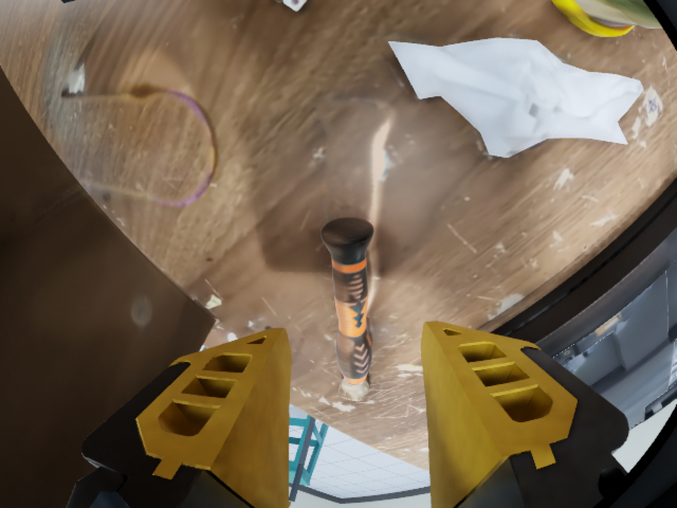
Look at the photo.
Compute the depth of the point at (609, 387) in camera coordinates.
11.8 cm
The white crumpled tissue at pixel (526, 100) — depth?
8.2 cm
Depth order question: does the point at (139, 151) come after the point at (557, 177) going away from the camera? True or false?
true
Which one's further back, the point at (93, 105) or the point at (359, 5)?
the point at (93, 105)
